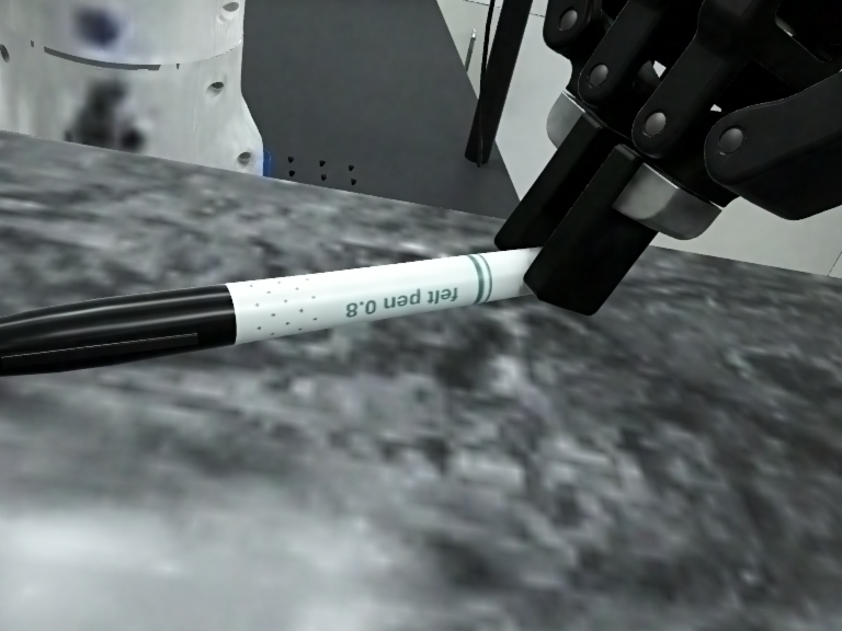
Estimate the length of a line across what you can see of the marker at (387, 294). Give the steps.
Real size: about 1.1 cm
Endpoints: (383, 265), (391, 317)
Apparent size = sqrt((391 - 383)^2 + (317 - 265)^2) = 53 px
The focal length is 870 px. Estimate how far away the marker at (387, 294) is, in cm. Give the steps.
Distance from the camera = focal length * real size / apparent size = 870 * 1.1 / 53 = 18.1 cm
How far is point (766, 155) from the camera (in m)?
0.153
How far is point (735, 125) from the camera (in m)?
0.159
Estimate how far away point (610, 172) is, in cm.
18.2
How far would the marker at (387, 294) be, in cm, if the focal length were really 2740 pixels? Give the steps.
Distance from the camera = focal length * real size / apparent size = 2740 * 1.1 / 53 = 56.9 cm
